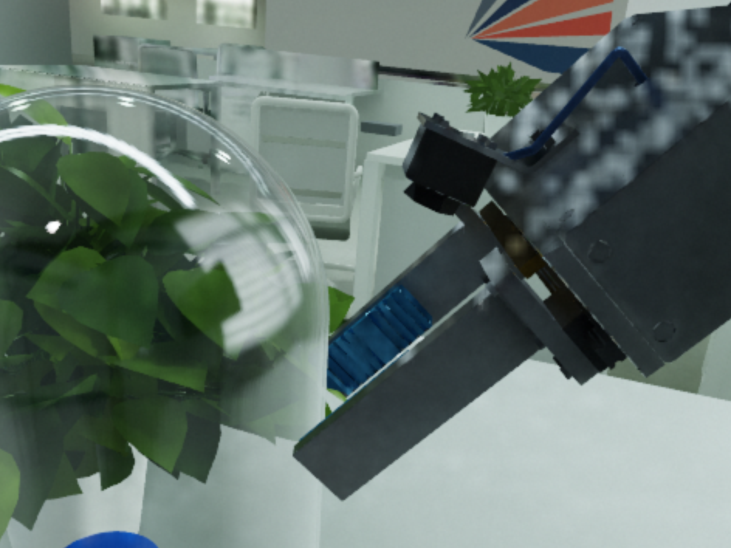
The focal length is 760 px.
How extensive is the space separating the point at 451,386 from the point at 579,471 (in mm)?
650

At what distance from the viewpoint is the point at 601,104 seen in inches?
9.16

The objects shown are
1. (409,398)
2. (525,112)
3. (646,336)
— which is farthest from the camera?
(525,112)

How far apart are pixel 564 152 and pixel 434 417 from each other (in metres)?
0.09

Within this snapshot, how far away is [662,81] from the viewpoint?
208mm

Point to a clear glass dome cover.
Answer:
(102, 417)

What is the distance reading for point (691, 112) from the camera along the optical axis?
176 millimetres

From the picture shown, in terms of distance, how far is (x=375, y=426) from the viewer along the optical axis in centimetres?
22.3

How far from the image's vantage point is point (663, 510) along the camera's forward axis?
0.75 m

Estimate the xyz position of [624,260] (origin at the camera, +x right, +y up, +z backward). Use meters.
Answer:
(0.060, 0.003, -0.176)

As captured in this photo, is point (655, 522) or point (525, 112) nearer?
point (525, 112)

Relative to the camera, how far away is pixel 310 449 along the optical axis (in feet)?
0.74

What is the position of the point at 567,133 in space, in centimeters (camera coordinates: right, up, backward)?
(6.0, 4.1, -22.7)

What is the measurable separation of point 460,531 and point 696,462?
13.13 inches

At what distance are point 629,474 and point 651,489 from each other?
0.03 meters

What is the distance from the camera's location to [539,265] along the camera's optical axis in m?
0.19

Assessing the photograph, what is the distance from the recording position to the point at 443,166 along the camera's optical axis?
0.754ft

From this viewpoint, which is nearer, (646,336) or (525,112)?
(646,336)
